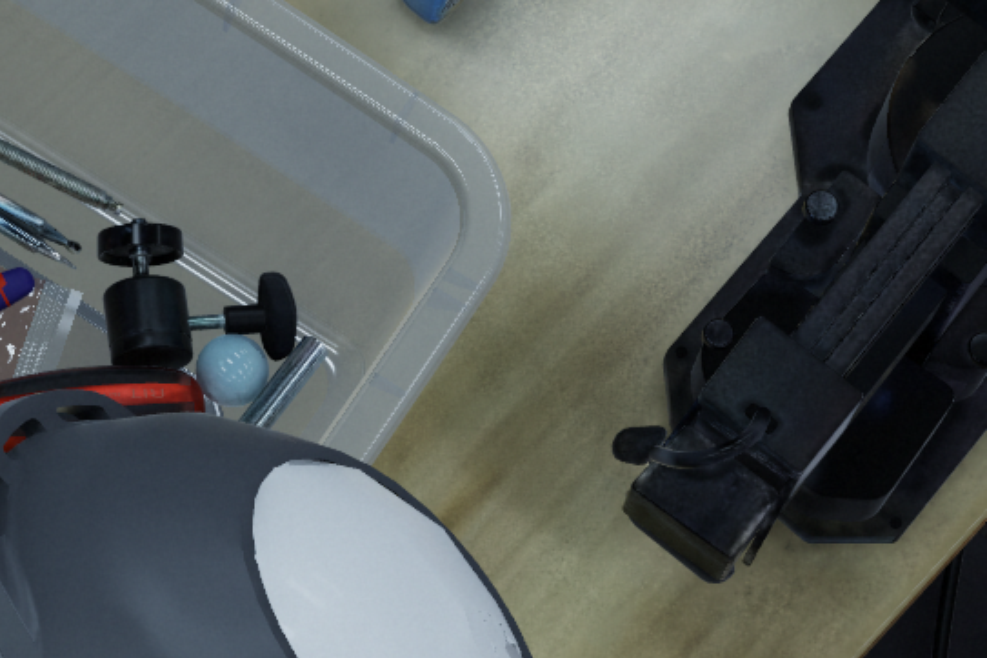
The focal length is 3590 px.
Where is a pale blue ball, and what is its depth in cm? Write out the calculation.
Position in the image: (228, 378)
Edge pixels: (196, 370), (269, 370)
Size in the image = 269 - 196 = 73 px
Physical size ~ 2.4 cm
Distance = focal length * physical size / size in the image = 3590 * 2.4 / 73 = 118.0 cm
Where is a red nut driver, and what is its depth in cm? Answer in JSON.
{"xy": [309, 346], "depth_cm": 121.6}
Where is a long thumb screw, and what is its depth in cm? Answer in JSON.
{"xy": [71, 186], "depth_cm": 123.6}
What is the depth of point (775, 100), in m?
1.286
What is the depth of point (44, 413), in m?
0.616
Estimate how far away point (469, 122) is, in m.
1.274
